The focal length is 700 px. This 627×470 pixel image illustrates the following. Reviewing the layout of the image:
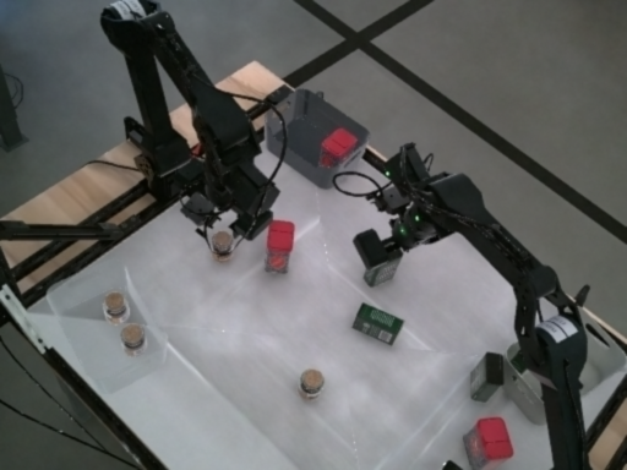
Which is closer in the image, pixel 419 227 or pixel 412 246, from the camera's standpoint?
pixel 419 227

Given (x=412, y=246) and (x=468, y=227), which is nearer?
(x=468, y=227)

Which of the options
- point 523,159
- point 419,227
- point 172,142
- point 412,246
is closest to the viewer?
point 419,227

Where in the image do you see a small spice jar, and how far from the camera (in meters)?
(129, 338), 1.143 meters

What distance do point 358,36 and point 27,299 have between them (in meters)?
2.137

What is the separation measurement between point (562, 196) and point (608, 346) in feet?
4.612

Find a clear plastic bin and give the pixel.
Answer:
(87, 299)

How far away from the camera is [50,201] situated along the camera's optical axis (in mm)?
1347

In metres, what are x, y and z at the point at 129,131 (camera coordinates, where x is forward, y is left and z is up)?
(1.451, 0.380, 0.213)

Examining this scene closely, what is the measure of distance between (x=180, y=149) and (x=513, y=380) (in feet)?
2.352

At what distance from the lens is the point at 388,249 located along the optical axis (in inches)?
46.00

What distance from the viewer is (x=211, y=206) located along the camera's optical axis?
3.677 feet

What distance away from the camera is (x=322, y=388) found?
3.817 feet

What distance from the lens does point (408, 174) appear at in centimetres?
108.0

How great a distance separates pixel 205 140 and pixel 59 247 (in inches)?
16.45

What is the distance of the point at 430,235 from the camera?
1.108 metres

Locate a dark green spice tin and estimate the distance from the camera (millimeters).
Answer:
(380, 320), 1221 millimeters

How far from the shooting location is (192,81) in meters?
1.027

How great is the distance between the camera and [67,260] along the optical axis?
50.42 inches

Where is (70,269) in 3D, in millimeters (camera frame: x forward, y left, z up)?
(1248, 431, -62)

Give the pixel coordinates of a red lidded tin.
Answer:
(492, 448)
